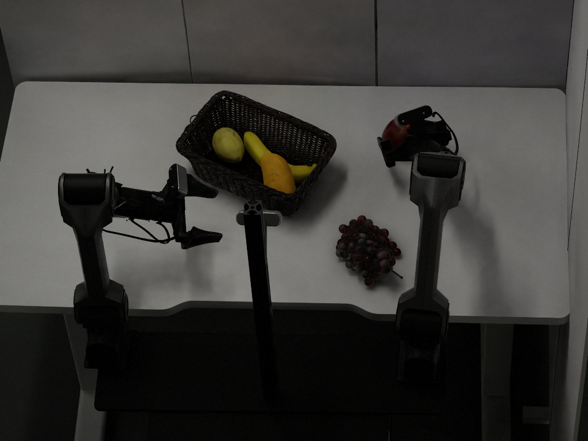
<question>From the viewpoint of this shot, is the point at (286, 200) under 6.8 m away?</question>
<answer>Yes</answer>
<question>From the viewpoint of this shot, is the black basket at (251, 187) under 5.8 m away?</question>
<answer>Yes</answer>
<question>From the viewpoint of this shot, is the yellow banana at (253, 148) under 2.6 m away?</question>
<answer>No</answer>
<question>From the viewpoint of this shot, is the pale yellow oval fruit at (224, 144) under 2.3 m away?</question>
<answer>No</answer>
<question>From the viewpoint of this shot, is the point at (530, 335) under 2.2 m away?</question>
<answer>No</answer>
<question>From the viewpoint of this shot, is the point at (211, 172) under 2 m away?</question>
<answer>No</answer>
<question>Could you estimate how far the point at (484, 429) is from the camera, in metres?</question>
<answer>4.79</answer>
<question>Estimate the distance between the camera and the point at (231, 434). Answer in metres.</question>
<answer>3.97</answer>
